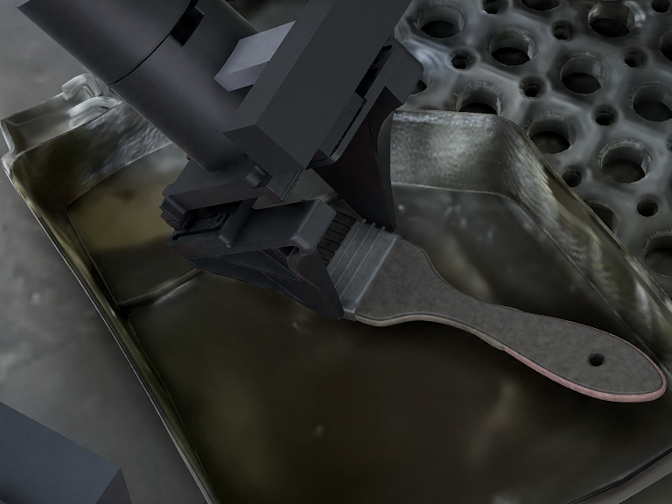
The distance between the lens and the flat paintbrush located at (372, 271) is 82.5 centimeters.
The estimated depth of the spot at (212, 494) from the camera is 75.2 centimeters.
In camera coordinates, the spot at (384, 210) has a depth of 82.2 centimeters.
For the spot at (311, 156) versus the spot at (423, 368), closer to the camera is the spot at (311, 156).
